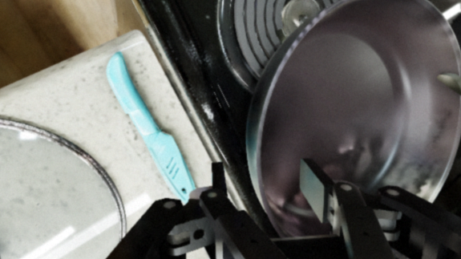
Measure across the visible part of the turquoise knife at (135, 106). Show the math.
Physical span ≈ 8.7 cm
Edges: (110, 59), (150, 134)
Apparent span = √((150 − 110)² + (134 − 59)²) = 85 px
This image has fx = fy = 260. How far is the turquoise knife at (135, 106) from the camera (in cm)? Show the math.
Depth = focal length × physical span ÷ apparent span = 260 × 8.7 ÷ 85 = 26.6 cm
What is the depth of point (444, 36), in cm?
27.6
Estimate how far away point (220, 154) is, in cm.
26.9
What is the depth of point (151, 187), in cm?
30.8
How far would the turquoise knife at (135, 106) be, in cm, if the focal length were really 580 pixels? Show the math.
Depth = focal length × physical span ÷ apparent span = 580 × 8.7 ÷ 85 = 59.4 cm
